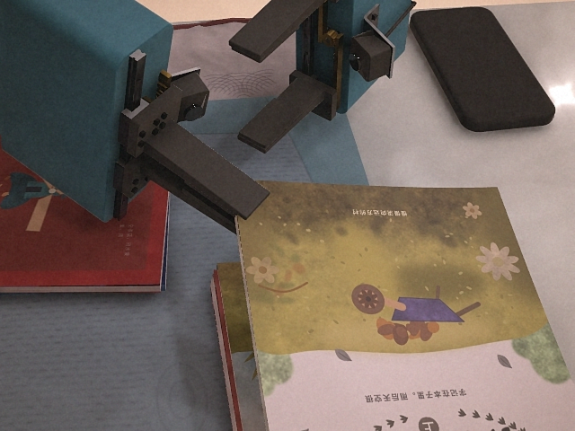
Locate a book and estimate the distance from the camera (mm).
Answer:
(225,360), 459 mm

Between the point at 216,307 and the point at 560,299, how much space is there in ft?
0.744

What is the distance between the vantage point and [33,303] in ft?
1.634

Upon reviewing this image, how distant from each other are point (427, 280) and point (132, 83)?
191 millimetres

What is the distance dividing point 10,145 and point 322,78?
0.730ft

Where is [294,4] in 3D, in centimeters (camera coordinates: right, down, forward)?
(0.4, -13.0, 49.3)

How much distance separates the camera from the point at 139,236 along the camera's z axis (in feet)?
1.717

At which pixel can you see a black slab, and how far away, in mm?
(490, 65), 681 mm

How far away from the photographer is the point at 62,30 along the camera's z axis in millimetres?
396

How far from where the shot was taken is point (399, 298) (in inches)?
17.03

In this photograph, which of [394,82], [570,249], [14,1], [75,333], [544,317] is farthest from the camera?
[394,82]

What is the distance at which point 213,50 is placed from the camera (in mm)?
692

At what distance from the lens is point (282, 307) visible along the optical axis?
1.341 ft

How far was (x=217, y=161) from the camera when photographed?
0.443 meters

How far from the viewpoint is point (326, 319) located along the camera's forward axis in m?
0.412

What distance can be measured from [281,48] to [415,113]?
0.135 meters

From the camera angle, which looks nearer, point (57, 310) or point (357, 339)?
point (357, 339)

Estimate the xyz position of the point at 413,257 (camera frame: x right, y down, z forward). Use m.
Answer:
(0.071, 0.023, 0.451)

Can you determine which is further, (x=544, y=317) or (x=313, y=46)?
(x=313, y=46)
